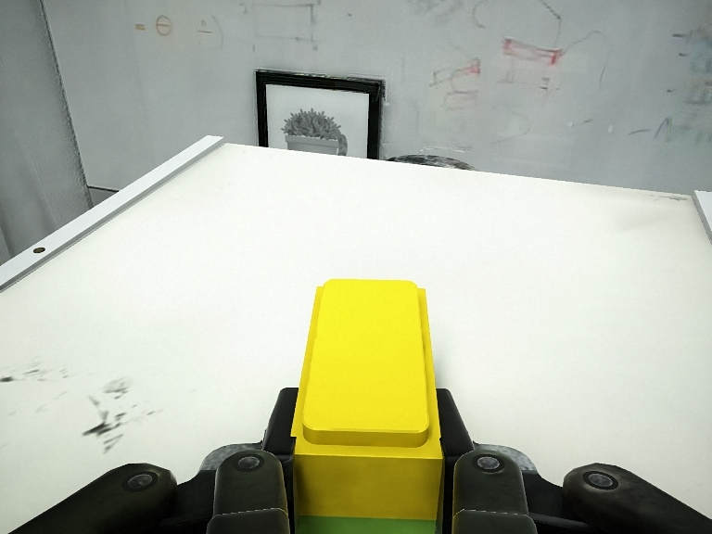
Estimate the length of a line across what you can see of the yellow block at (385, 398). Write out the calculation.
Physical size ≈ 3.2 cm
Endpoints: (297, 396), (437, 400)
Size in the image = √((437 - 297)² + (400 - 396)²) = 140 px
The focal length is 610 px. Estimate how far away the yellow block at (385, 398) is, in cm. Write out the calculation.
Distance = focal length · physical size / size in the image = 610 · 3.2 / 140 = 13.9 cm
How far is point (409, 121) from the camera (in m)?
1.203
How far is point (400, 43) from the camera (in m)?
1.133
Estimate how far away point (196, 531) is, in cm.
10.6
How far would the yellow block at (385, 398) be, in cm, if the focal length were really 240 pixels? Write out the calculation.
Distance = focal length · physical size / size in the image = 240 · 3.2 / 140 = 5.5 cm
